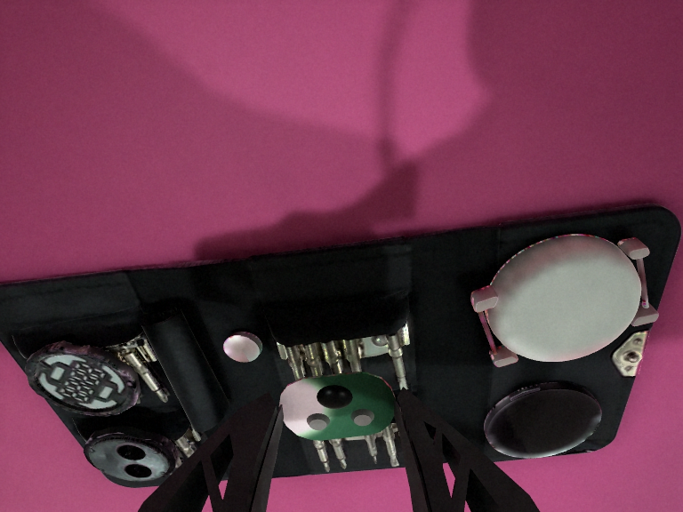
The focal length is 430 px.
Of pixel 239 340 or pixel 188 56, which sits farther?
pixel 239 340

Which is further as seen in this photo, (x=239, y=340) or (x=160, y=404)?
(x=160, y=404)

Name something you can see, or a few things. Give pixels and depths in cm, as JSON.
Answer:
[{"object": "round watch display disc", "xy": [67, 384], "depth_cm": 13.7}, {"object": "green white circuit board", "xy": [353, 404], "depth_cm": 11.6}, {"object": "white watch case", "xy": [579, 314], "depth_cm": 11.9}, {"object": "black round watch glass", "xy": [517, 416], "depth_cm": 15.1}]

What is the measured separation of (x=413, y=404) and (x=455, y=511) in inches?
1.24

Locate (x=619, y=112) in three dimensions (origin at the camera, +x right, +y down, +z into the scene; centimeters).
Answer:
(6.6, -3.4, 10.2)

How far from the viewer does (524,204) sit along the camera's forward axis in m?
0.114

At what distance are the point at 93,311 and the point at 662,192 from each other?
16.6 centimetres

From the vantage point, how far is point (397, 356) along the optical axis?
130 mm

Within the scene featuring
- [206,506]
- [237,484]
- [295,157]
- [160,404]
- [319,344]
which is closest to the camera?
[237,484]

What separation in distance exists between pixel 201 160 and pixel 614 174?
0.106 metres

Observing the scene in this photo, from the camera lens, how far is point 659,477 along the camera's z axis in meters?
0.182

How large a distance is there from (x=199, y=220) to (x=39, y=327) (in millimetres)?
67

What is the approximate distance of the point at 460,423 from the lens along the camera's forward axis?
0.161m

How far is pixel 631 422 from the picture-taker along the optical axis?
0.163 meters

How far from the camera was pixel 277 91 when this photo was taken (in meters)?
0.099

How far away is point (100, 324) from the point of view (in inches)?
5.13

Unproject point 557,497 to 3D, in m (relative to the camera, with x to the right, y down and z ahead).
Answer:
(0.096, 0.108, 0.191)

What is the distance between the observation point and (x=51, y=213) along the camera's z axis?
117 mm
